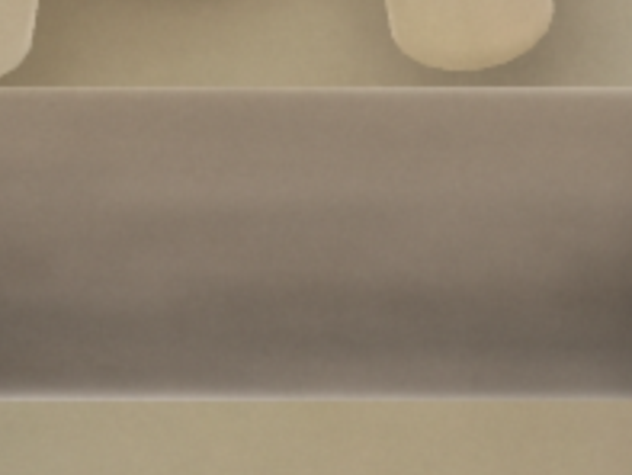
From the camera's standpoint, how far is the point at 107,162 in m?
0.101

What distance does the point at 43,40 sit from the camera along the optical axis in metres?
0.218

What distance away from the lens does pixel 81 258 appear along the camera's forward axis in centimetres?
10.0

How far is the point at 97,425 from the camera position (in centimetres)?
19.1

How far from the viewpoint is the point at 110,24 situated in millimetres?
221

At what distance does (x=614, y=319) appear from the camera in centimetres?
10.2

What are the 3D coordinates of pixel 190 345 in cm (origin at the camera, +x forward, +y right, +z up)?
(10.2, -0.6, -0.5)

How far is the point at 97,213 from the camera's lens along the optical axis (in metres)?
0.100

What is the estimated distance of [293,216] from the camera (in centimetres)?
10.0

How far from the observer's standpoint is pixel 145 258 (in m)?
0.100
